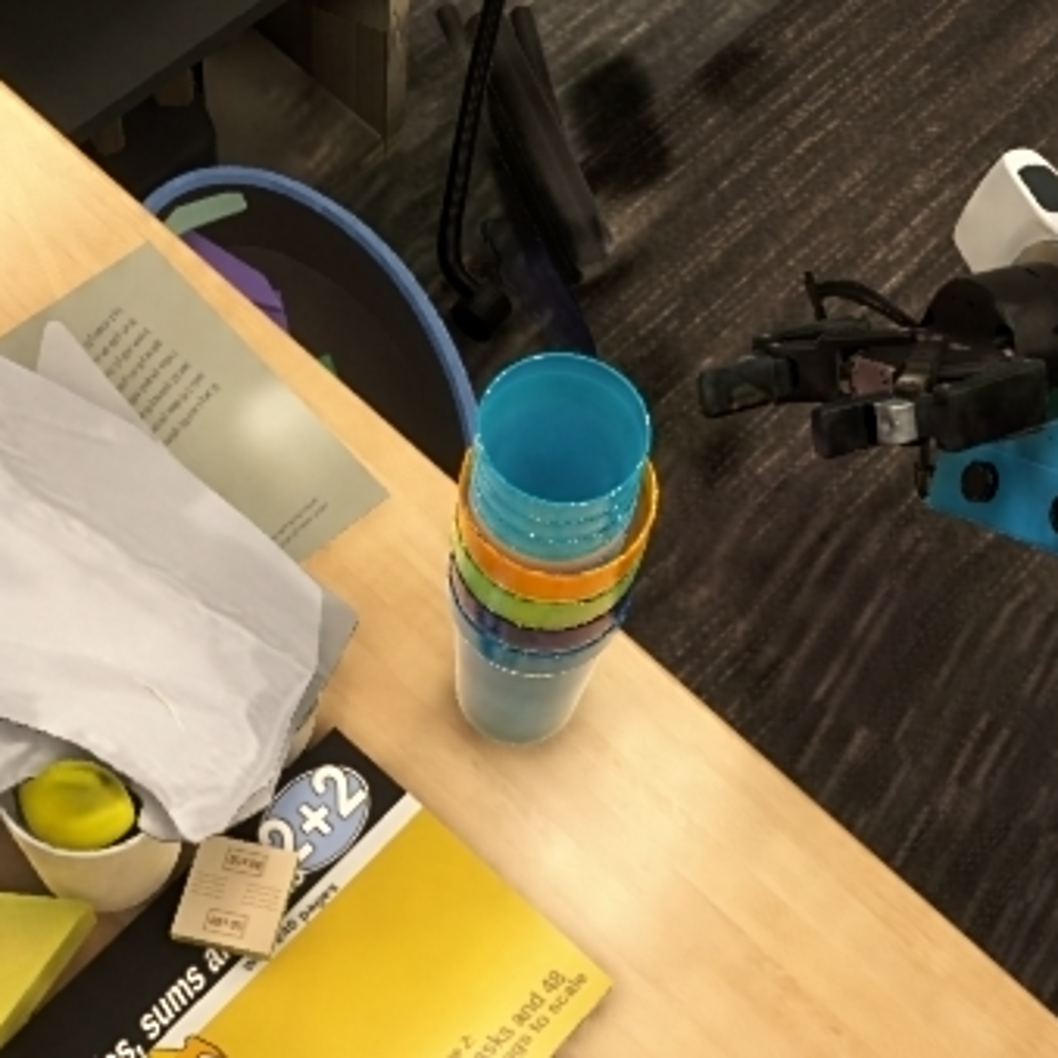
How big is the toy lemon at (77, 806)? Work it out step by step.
Actual size ≈ 4.5 cm
Endpoints: (42, 771), (113, 842)
Size in pixels = sqrt((113 - 42)^2 + (842 - 771)^2) = 100 px
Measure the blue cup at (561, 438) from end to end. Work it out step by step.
Actual size ≈ 7.5 cm
Endpoints: (475, 438), (649, 438)
Size in pixels = 649 - 475 = 174 px
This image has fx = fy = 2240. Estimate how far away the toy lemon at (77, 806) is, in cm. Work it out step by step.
Depth = focal length * actual size / size in pixels = 2240 * 4.5 / 100 = 100.8 cm
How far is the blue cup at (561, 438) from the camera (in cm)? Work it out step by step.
Depth = focal length * actual size / size in pixels = 2240 * 7.5 / 174 = 96.6 cm
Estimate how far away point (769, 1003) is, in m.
1.113
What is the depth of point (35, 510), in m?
1.086
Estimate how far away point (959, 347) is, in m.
0.988
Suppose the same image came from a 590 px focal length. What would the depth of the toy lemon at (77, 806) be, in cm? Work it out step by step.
Depth = focal length * actual size / size in pixels = 590 * 4.5 / 100 = 26.6 cm
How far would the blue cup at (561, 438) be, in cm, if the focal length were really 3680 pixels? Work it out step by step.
Depth = focal length * actual size / size in pixels = 3680 * 7.5 / 174 = 158.6 cm
